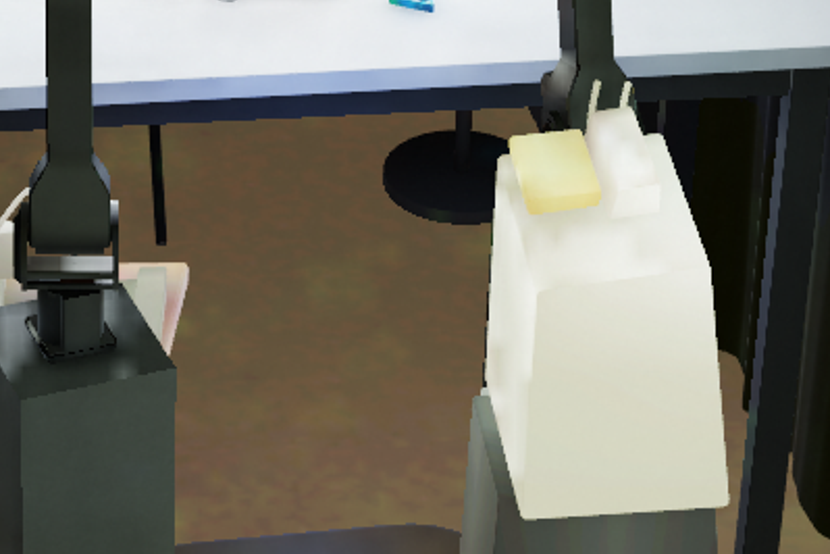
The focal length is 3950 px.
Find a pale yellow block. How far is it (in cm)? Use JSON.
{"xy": [556, 184], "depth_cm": 325.1}
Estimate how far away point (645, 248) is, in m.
3.195
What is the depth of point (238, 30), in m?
3.880
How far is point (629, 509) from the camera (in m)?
3.301
